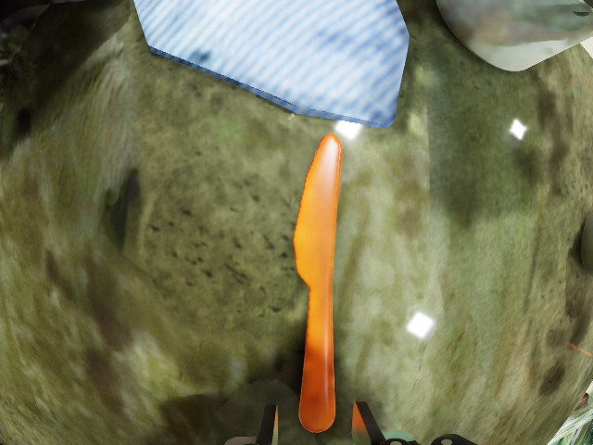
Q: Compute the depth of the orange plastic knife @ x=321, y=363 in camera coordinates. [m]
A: Roughly 0.145 m.
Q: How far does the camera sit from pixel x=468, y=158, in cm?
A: Roughly 15.0 cm.
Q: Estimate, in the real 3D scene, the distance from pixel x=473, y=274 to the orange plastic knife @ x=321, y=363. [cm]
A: Roughly 10.3 cm.
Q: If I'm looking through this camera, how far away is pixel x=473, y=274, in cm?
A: Roughly 15.3 cm.
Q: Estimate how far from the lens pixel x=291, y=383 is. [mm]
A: Roughly 155 mm.
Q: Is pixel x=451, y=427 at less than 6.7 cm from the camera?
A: No.
